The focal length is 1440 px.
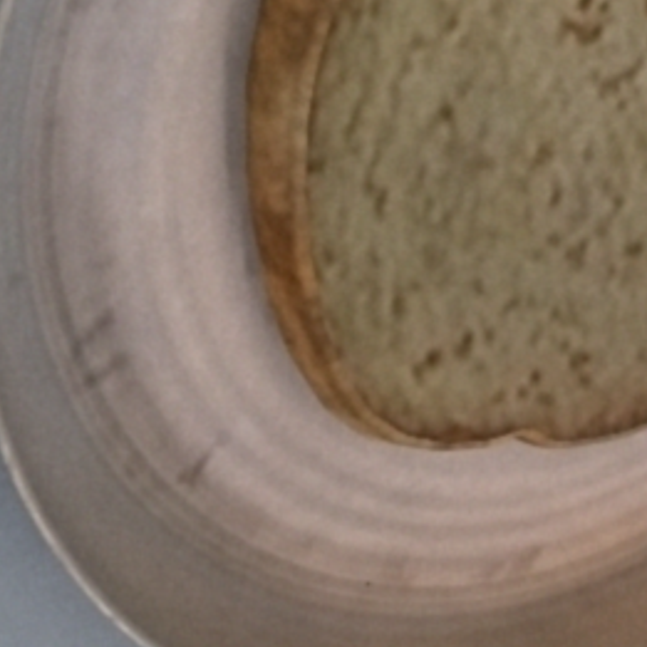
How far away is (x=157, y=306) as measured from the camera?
0.813ft

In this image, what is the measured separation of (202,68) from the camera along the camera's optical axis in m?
0.23

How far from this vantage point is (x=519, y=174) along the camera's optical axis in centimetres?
24.2

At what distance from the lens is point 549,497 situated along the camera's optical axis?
301 mm

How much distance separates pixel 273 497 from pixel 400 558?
34mm

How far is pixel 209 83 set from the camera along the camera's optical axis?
0.766 feet

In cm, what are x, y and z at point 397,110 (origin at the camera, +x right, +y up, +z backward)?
(1.2, 3.4, -22.8)

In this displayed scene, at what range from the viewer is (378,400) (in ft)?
0.83

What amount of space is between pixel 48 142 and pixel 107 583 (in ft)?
0.23

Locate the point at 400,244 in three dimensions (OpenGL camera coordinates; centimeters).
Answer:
(1.3, 1.3, -23.9)

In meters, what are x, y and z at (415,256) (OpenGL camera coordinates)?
(0.015, 0.011, -0.242)

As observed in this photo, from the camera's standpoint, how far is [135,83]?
229 millimetres

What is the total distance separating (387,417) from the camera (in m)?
0.25

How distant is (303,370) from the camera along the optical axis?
25.3 centimetres

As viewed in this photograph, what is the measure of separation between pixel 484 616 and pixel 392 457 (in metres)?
0.05
